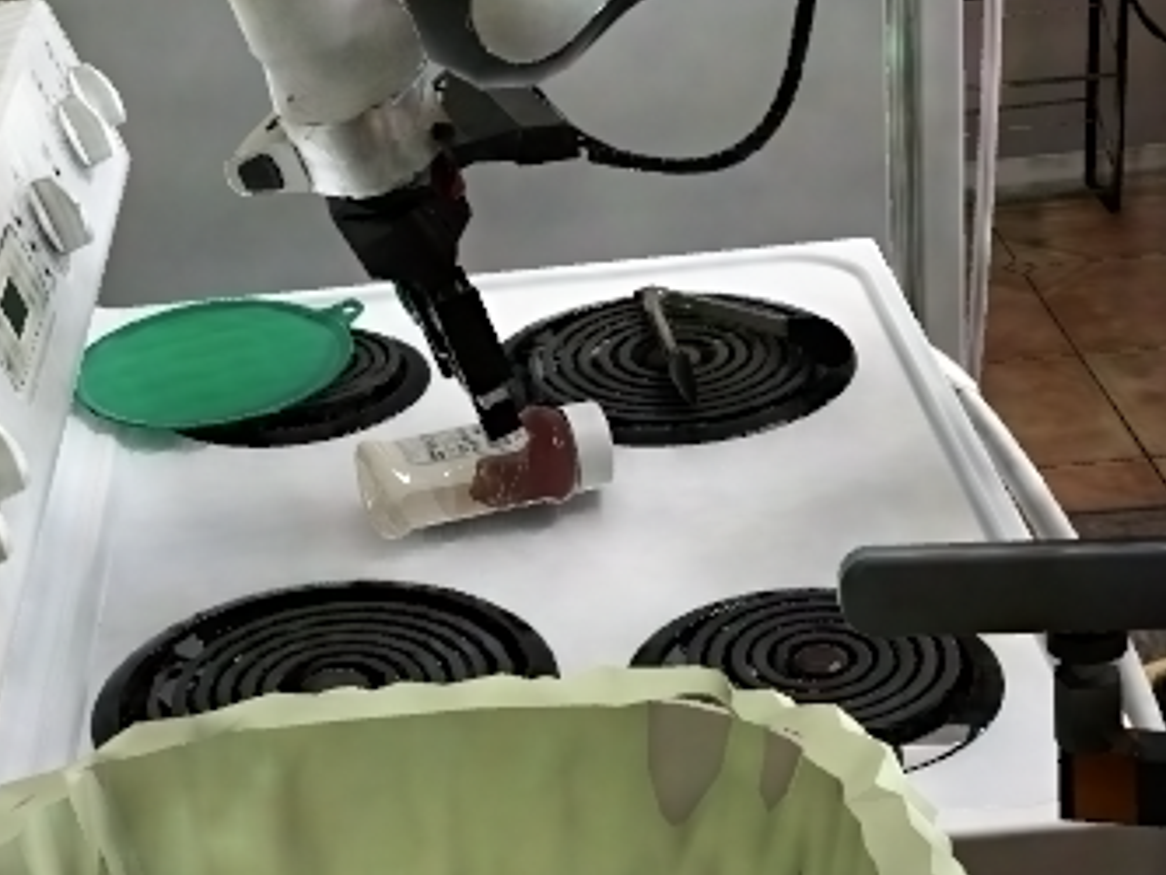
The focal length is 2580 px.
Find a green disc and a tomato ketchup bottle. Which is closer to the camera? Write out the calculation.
Green disc: pixel (127, 386), depth ≈ 173.6 cm
Tomato ketchup bottle: pixel (446, 460), depth ≈ 151.0 cm
Depths: 151.0 < 173.6
Answer: tomato ketchup bottle
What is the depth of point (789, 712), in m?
0.908
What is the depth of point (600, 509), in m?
1.546
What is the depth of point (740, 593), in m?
1.428
